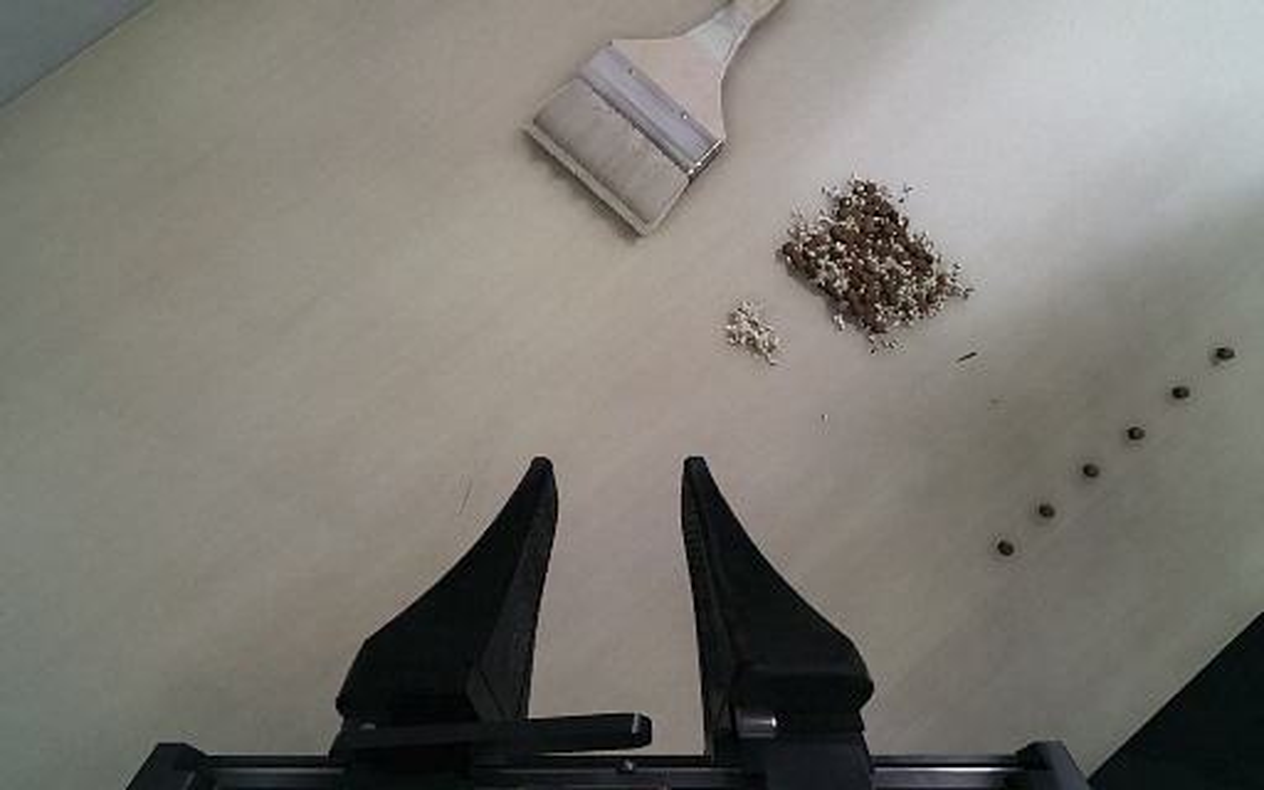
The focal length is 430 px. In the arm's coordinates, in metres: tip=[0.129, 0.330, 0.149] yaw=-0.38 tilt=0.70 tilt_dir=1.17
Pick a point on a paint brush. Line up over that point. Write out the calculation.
Paint brush: at (618, 134)
Going straight down, the gripper lands at: (620, 452)
Offset right in the image: about -0.002 m
Offset up in the image: about 0.186 m
Image right, in the arm's axes = (cos(yaw), sin(yaw)) = (cos(-0.38), sin(-0.38)) = (0.929, -0.371)
Image up, in the arm's axes = (-sin(yaw), cos(yaw)) = (0.371, 0.929)
Move = offset right * image right + offset up * image up = -0.002 * (0.929, -0.371) + 0.186 * (0.371, 0.929) = (0.067, 0.174) m
New position = tip + move = (0.129, 0.330) + (0.067, 0.174) = (0.196, 0.504) m
Distance to move = sqrt(0.067^2 + 0.174^2) = 0.186 m
Lined up to begin with (within 0.02 m)? 0.186 >= 0.02, so no
